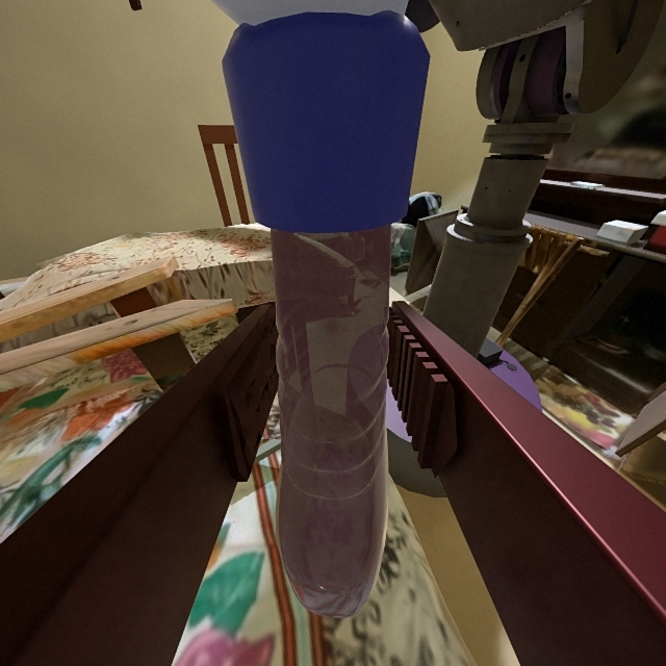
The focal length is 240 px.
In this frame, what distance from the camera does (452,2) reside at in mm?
311

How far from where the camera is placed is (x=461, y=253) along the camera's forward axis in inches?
19.65

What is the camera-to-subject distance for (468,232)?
0.48m

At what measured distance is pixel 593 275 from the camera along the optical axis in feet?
3.23

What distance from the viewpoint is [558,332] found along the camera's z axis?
1.15 metres

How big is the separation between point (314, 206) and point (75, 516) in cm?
4.1

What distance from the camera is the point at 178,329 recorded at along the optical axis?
0.721 ft

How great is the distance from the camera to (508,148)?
403 mm

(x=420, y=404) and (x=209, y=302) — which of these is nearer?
(x=420, y=404)

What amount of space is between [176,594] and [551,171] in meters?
1.82

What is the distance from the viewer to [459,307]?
550 mm

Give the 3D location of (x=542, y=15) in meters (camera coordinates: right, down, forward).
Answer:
(0.230, -0.349, 0.267)

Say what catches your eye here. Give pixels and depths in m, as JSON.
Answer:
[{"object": "chair", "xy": [219, 135], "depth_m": 1.341}, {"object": "purple spray bottle", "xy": [317, 465], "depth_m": 0.063}, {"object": "folded wooden stand", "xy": [557, 254], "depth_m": 0.904}, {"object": "small white box", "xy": [609, 233], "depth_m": 0.919}]

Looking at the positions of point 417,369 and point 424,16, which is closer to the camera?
point 417,369

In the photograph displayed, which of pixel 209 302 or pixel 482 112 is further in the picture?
pixel 482 112

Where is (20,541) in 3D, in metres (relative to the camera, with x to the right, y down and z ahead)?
(-0.024, 0.016, 0.019)

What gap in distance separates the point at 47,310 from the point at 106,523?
1.038ft

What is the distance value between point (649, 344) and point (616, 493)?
1694mm
